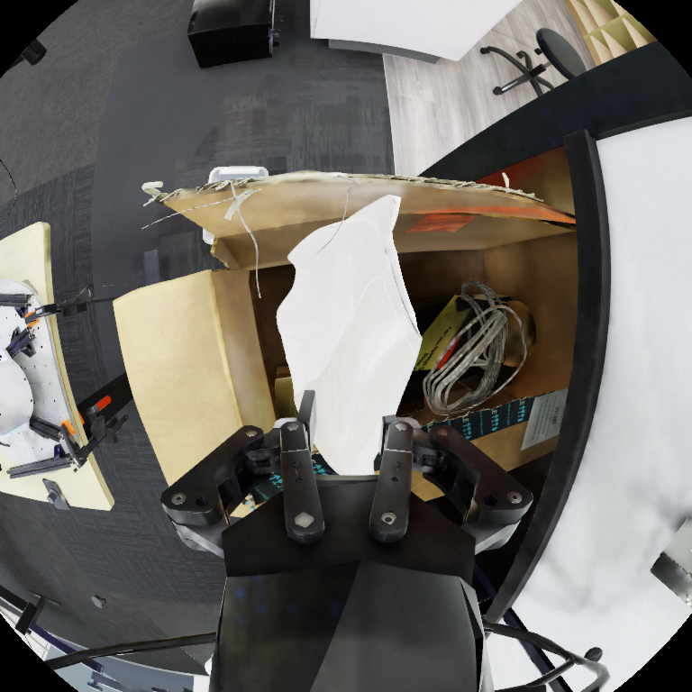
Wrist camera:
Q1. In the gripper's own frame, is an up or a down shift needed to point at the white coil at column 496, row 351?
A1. It's down.

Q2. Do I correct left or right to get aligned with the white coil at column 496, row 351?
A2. Right, no doubt.

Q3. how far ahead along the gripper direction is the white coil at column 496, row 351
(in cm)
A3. About 14.3 centimeters along the axis.

